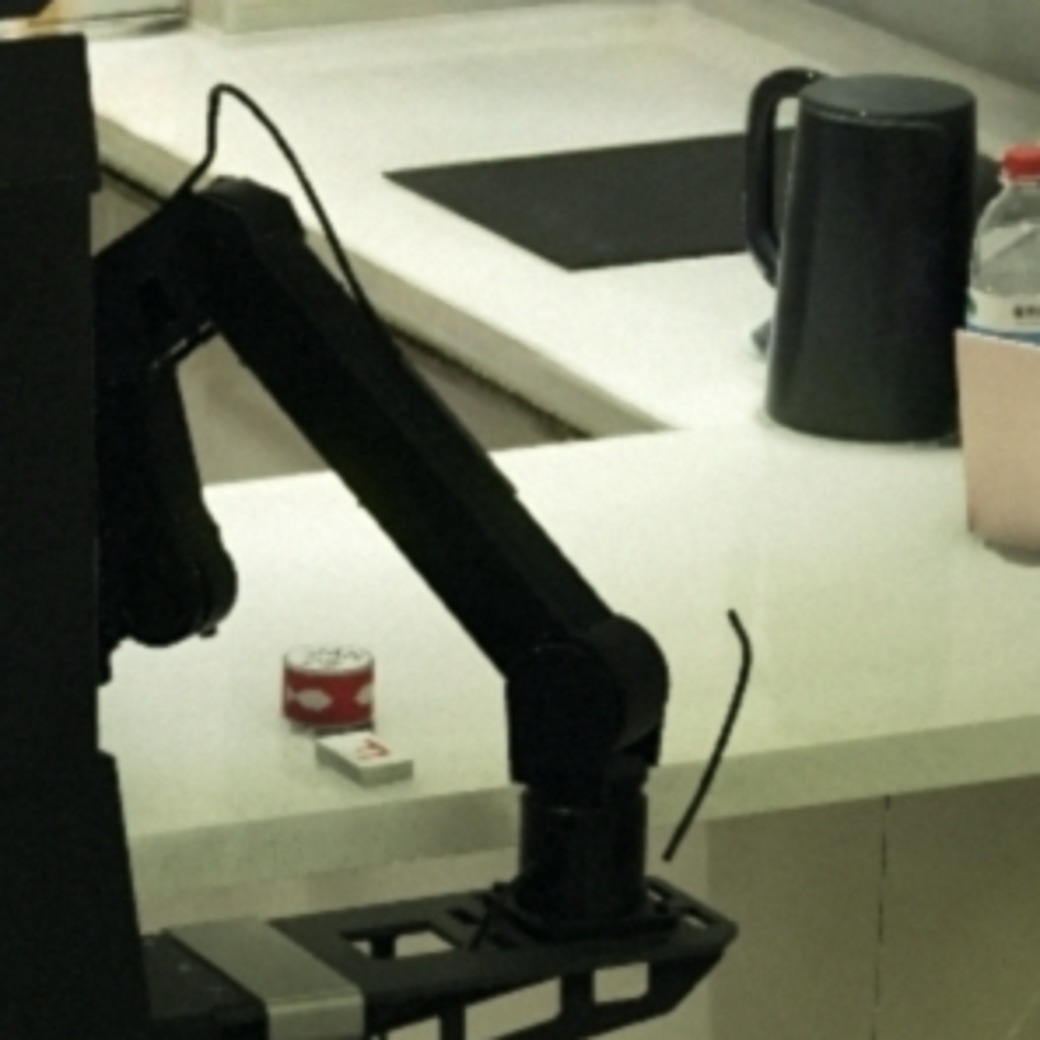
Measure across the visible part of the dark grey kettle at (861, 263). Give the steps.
True size ~ 24.8 cm
Edges: (861, 74), (861, 444)
Size in the image = 444 - 74 = 370 px
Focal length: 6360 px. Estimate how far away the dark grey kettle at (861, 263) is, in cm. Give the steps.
Distance = focal length * true size / size in the image = 6360 * 24.8 / 370 = 426.3 cm
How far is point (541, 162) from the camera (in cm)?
497.6
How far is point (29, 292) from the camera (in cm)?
302.6
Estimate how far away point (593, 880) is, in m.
3.269
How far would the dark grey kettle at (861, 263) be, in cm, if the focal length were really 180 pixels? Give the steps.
Distance = focal length * true size / size in the image = 180 * 24.8 / 370 = 12.1 cm
